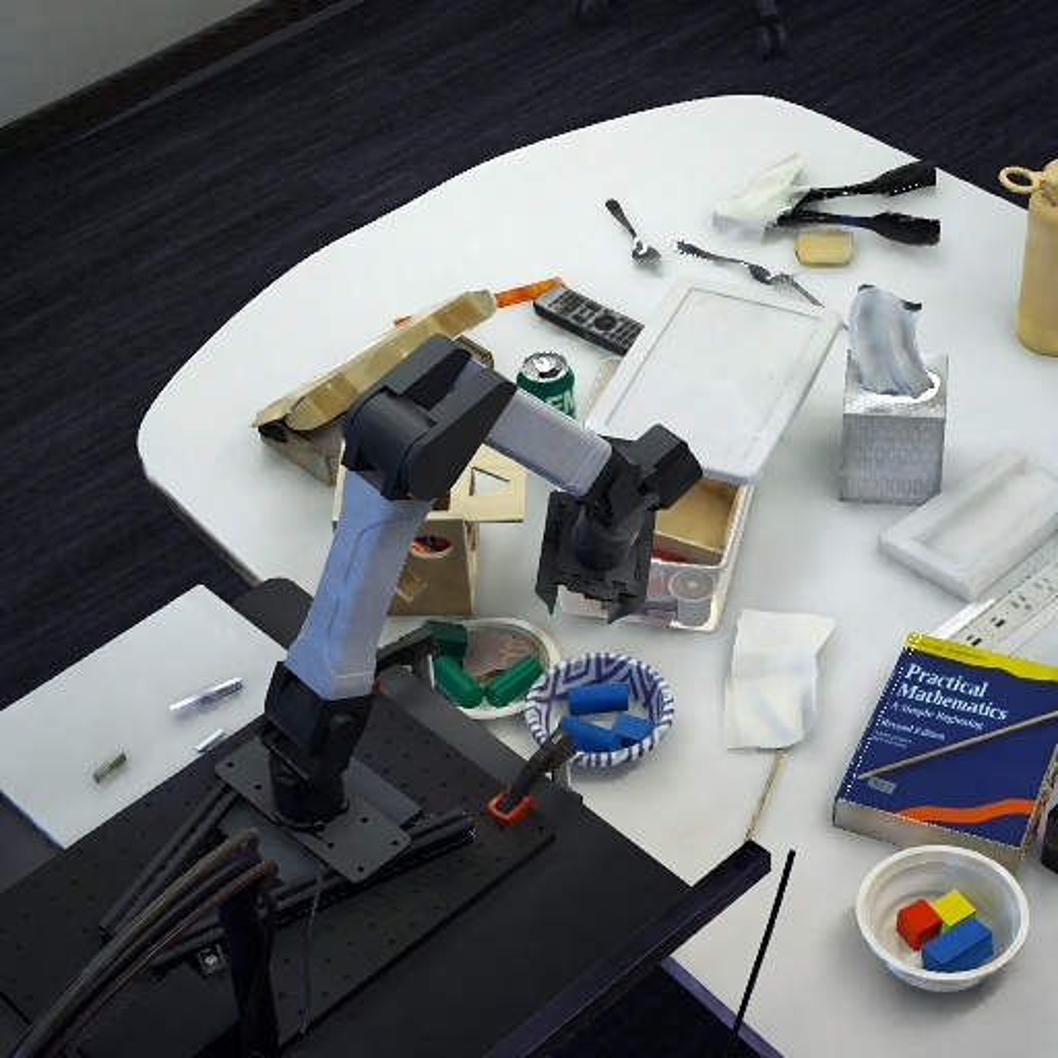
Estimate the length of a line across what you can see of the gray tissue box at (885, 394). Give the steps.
Actual size ≈ 10.8 cm
Opposite edges: (845, 393), (946, 398)
Size in the image = sqrt((946 - 845)^2 + (398 - 393)^2) = 101 px
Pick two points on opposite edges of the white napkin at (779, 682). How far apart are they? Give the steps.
Actual size ≈ 9.4 cm
Opposite edges: (729, 672), (815, 689)
Size in the image = sqrt((815 - 729)^2 + (689 - 672)^2) = 88 px
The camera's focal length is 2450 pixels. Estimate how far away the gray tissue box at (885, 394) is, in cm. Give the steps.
Distance from the camera = focal length * actual size / size in the image = 2450 * 10.8 / 101 = 262.0 cm
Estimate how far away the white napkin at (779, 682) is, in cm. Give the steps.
Distance from the camera = focal length * actual size / size in the image = 2450 * 9.4 / 88 = 261.7 cm
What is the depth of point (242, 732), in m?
2.30
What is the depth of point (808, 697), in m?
2.47
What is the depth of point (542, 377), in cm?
278.7
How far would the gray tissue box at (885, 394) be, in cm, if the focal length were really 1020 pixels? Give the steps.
Distance from the camera = focal length * actual size / size in the image = 1020 * 10.8 / 101 = 109.1 cm
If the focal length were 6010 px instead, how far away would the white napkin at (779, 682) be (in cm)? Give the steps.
Distance from the camera = focal length * actual size / size in the image = 6010 * 9.4 / 88 = 642.0 cm
